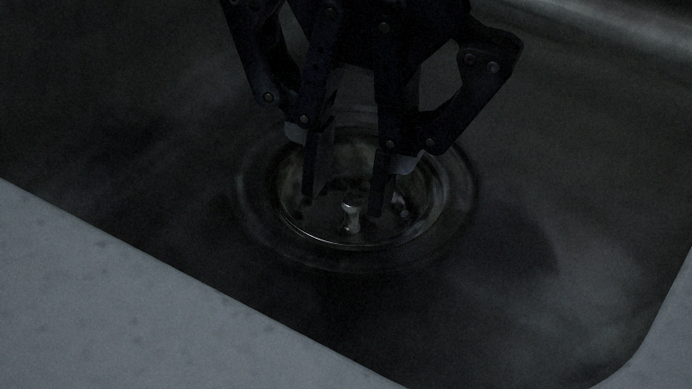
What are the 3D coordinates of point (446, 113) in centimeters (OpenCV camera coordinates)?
(4.3, -3.5, 43.9)

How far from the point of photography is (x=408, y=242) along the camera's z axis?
464 millimetres

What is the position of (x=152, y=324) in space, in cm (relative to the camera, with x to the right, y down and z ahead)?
(-4.5, 3.0, 23.5)

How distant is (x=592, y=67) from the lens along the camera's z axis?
0.560 metres

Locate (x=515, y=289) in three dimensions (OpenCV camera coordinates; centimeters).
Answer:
(7.4, 4.1, 44.2)

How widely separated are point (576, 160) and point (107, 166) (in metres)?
0.228

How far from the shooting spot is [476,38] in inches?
16.80

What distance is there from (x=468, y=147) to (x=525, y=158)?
29 millimetres

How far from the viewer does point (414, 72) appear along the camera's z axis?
456 millimetres

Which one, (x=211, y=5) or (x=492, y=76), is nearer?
(x=492, y=76)

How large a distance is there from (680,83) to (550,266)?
163mm

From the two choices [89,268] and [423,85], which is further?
[423,85]

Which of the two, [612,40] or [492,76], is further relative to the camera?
[612,40]

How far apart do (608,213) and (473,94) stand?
0.323 feet

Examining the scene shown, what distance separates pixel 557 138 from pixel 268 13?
0.164 metres

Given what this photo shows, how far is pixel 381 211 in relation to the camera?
18.94 inches

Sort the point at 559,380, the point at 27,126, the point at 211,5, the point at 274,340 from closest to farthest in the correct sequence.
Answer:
the point at 274,340 < the point at 559,380 < the point at 27,126 < the point at 211,5

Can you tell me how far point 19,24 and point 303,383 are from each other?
0.246 meters

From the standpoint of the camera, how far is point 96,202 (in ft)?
1.531

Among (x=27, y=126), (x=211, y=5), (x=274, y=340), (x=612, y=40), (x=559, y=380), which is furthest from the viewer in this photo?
(x=612, y=40)

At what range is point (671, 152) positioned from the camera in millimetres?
510

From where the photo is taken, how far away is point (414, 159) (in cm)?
46.3

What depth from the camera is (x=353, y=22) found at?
0.436 meters
